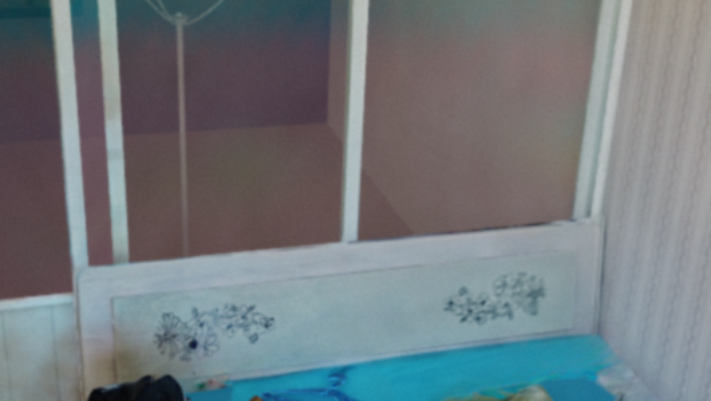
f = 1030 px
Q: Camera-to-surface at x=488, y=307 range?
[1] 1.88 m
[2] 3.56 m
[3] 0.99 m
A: 2
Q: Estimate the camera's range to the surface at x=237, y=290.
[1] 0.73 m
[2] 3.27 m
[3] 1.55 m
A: 2
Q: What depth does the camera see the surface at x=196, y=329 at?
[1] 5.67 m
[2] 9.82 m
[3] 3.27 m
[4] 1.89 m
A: 3
